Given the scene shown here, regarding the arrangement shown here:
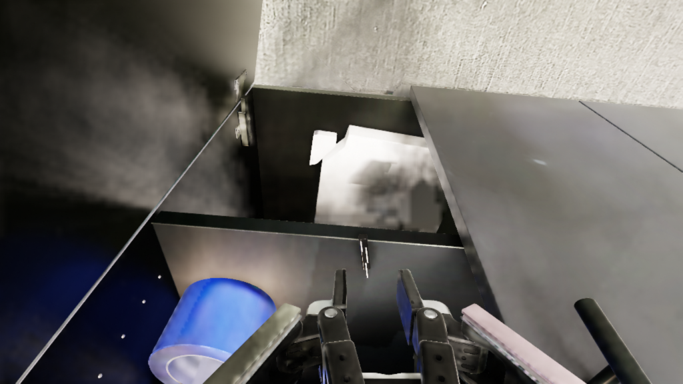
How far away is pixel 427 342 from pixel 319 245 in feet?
0.65

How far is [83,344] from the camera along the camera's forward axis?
232 mm

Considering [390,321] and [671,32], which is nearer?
[390,321]

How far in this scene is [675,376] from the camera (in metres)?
0.20

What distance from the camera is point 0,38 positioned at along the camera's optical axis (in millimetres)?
127

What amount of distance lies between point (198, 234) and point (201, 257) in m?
0.03

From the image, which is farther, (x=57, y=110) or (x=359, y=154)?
(x=359, y=154)

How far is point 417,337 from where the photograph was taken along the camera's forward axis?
13.4 centimetres

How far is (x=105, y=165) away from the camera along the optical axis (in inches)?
8.37

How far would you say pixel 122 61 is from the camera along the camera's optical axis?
20.5 centimetres

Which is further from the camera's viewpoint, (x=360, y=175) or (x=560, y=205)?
(x=360, y=175)

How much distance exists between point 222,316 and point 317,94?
0.42m

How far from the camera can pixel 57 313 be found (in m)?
0.20

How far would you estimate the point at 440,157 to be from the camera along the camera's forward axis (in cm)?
39.0

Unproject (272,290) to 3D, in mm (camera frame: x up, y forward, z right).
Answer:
(-109, 358, -76)

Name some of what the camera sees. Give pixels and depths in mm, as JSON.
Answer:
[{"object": "dark grey panel", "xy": [668, 135], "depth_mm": 494}]

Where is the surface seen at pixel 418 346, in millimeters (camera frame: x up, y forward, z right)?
(-61, 128, 30)

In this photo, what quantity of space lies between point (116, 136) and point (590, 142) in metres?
0.56
